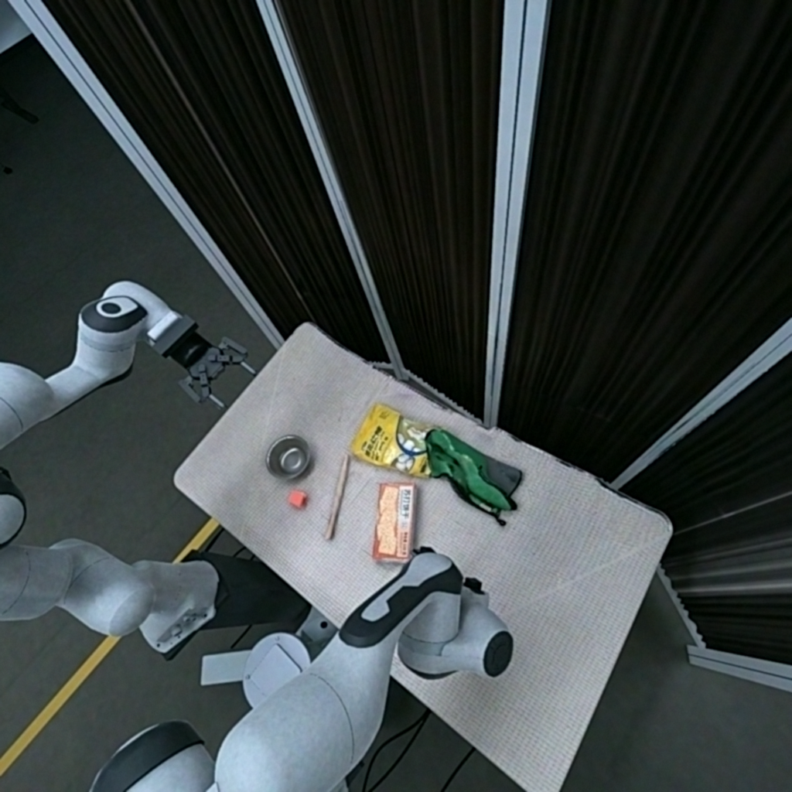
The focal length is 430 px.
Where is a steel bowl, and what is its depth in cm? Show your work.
Position in the image: (280, 456)
Endpoints: (270, 474), (304, 440)
Apparent size = sqrt((304 - 270)^2 + (474 - 440)^2) = 48 px
Real size: about 13.3 cm
Depth = focal length * real size / apparent size = 430 * 13.3 / 48 = 119.1 cm
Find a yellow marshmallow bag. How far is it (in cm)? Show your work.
Position in the image: (390, 444)
Endpoints: (360, 428), (426, 451)
Apparent size = sqrt((426 - 360)^2 + (451 - 428)^2) = 70 px
Real size: about 20.9 cm
Depth = focal length * real size / apparent size = 430 * 20.9 / 70 = 128.4 cm
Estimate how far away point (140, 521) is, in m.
2.037
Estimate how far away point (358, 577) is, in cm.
109.3
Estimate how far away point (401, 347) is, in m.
1.836
